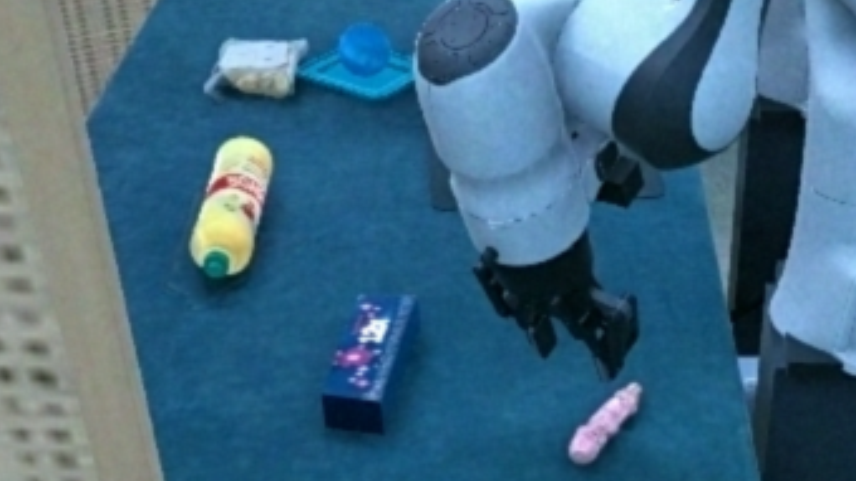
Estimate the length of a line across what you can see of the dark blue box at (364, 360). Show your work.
Actual size ≈ 6.1 cm
Endpoints: (337, 351), (405, 374)
Size in the image = √((405 − 337)² + (374 − 351)²) = 72 px
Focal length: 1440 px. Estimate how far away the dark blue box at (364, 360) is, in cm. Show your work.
Distance = focal length × actual size ÷ size in the image = 1440 × 6.1 ÷ 72 = 122.0 cm
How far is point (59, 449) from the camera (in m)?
0.815
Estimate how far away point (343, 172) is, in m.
1.569
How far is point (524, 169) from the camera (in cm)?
93.4
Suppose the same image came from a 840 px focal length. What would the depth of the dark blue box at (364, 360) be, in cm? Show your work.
Distance = focal length × actual size ÷ size in the image = 840 × 6.1 ÷ 72 = 71.2 cm
